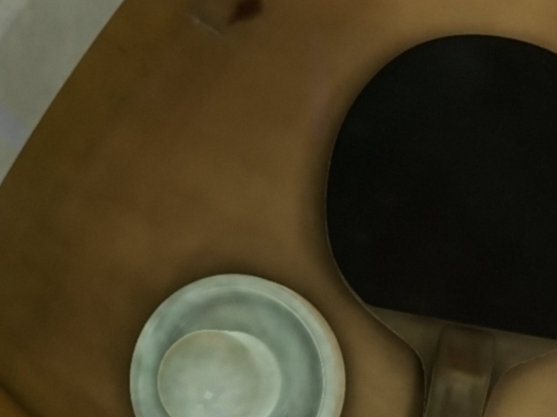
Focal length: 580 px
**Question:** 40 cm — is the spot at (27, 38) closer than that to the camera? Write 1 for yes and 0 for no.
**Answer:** 1

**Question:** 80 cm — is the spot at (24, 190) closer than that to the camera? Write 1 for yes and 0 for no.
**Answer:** 1

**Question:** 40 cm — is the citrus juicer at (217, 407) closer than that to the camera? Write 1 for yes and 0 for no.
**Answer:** 1

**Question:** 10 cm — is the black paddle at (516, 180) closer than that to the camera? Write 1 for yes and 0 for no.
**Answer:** 0

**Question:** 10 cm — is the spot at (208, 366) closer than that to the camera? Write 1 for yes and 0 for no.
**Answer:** 0

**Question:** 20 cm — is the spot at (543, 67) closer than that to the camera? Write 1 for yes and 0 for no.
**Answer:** 0

